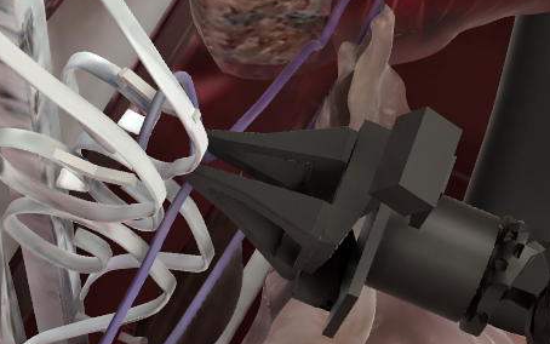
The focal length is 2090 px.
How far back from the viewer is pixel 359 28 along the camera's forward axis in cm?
129.1

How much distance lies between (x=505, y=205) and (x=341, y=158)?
64.0cm

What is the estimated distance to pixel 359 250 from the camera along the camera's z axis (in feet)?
3.386

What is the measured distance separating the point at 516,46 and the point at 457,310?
0.711 meters

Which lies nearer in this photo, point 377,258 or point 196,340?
point 377,258

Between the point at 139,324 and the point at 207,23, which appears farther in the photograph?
the point at 139,324

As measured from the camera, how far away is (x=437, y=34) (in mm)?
1320

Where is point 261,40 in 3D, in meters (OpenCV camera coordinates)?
(-0.009, -0.083, 1.314)

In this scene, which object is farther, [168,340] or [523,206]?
[523,206]

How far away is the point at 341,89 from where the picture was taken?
1.205 metres

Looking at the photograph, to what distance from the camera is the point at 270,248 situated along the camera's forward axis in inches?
41.36

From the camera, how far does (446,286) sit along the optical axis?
1.019 meters

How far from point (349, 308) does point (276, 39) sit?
34.4 centimetres

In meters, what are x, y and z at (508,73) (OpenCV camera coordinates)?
(0.190, -0.081, 1.704)

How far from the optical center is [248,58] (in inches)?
52.83

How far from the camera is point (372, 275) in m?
1.025

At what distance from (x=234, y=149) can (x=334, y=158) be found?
0.179 feet
